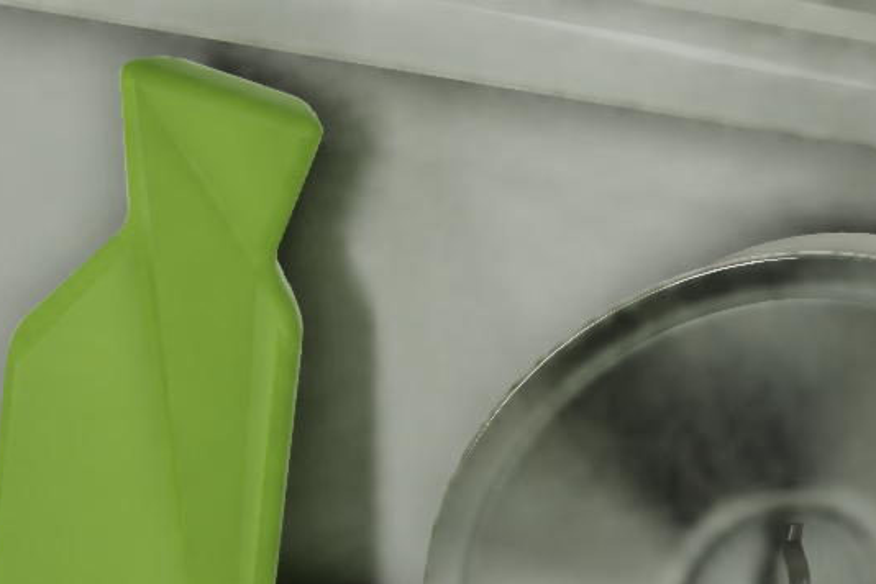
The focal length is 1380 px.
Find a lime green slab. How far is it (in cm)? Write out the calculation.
Location: (105, 504)
Edges: (5, 374), (295, 406)
Size in pixels = sqrt((295 - 5)^2 + (406 - 374)^2) = 292 px
True size ≈ 4.0 cm
Depth = focal length * true size / size in pixels = 1380 * 4.0 / 292 = 18.9 cm
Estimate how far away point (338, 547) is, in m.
0.24
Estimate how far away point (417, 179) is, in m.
0.21
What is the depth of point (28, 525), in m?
0.20
